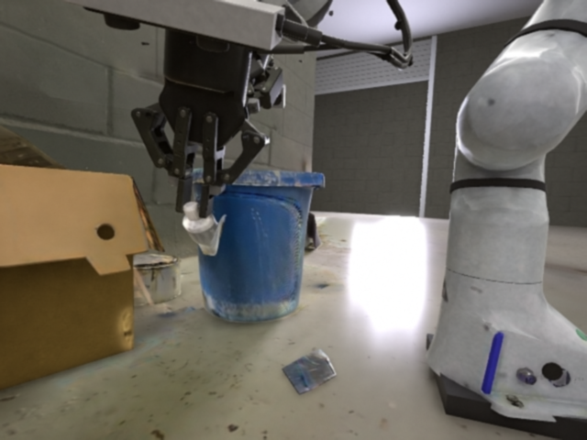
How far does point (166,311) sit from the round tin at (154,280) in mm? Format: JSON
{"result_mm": 76}
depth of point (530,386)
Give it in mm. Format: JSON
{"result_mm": 348}
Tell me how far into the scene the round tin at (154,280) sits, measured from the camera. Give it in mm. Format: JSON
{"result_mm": 662}
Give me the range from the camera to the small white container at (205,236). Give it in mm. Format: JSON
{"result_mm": 330}
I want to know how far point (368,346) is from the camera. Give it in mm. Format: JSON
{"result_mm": 512}
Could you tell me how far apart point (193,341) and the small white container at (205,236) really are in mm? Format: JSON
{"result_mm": 270}
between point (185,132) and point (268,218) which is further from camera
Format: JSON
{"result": "point (268,218)"}
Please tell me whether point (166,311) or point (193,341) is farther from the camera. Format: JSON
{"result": "point (166,311)"}
